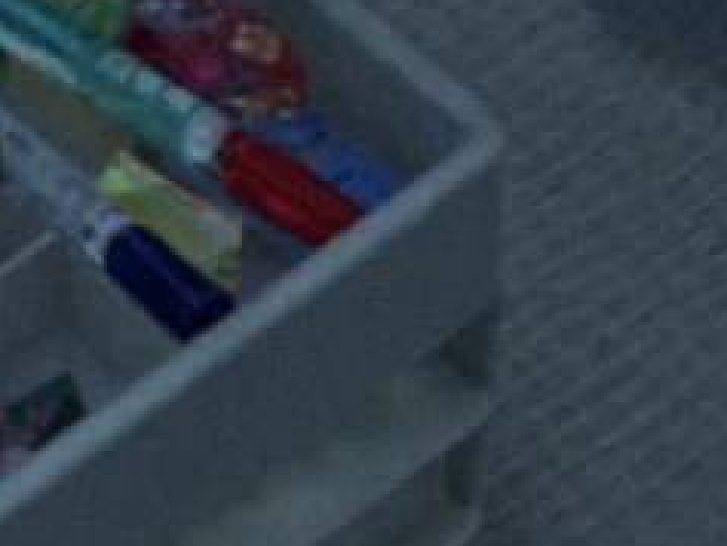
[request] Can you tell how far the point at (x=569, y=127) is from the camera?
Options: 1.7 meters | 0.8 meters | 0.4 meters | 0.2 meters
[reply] 1.7 meters
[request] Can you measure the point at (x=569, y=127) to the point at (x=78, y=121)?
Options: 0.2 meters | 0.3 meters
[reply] 0.3 meters
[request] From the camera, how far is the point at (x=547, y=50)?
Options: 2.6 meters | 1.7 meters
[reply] 1.7 meters
